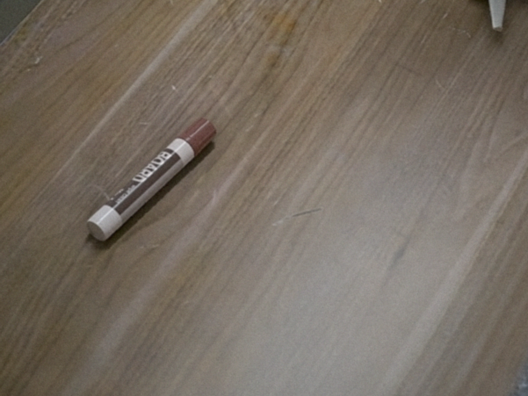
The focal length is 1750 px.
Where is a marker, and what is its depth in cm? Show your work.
Location: (131, 202)
Opposite edges: (92, 234), (188, 144)
Size in pixels = √((188 − 92)² + (234 − 144)²) = 132 px
True size ≈ 9.7 cm
Distance = focal length × true size / size in pixels = 1750 × 9.7 / 132 = 128.6 cm
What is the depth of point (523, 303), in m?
1.207
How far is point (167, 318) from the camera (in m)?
1.179
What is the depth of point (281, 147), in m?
1.279
